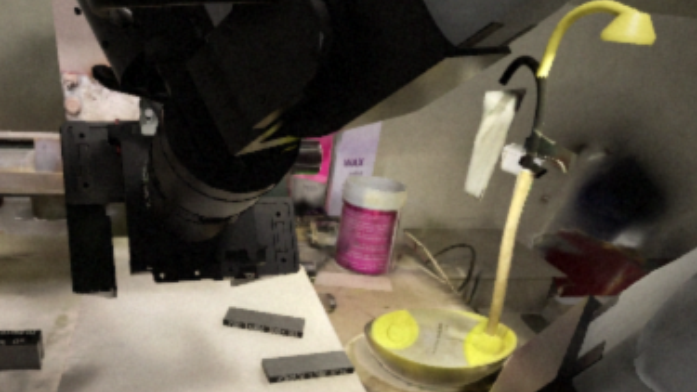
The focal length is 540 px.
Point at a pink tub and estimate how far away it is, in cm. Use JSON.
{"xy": [372, 199], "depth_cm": 79.1}
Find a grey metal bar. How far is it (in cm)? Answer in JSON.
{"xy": [298, 372], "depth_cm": 40.8}
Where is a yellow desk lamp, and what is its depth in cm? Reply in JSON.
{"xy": [447, 361], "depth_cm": 60.3}
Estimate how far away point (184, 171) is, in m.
0.208
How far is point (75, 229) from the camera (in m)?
0.309
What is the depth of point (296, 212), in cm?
104.6
